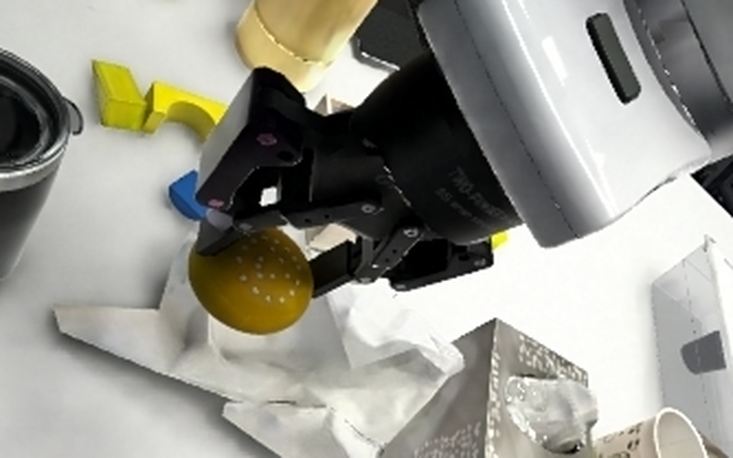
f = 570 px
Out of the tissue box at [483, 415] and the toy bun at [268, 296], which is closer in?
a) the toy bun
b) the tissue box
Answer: a) the toy bun
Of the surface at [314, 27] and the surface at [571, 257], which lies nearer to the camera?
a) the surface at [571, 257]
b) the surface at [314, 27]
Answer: b) the surface at [314, 27]
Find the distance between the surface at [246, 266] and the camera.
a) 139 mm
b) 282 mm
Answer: b) 282 mm
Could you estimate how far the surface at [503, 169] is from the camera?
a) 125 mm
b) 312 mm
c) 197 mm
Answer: a) 125 mm
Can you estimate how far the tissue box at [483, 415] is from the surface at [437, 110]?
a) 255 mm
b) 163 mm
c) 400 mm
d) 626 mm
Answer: a) 255 mm
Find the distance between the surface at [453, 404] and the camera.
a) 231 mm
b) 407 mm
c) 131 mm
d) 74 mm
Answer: b) 407 mm
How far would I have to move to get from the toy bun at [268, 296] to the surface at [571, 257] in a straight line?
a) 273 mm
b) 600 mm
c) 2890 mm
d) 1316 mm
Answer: b) 600 mm
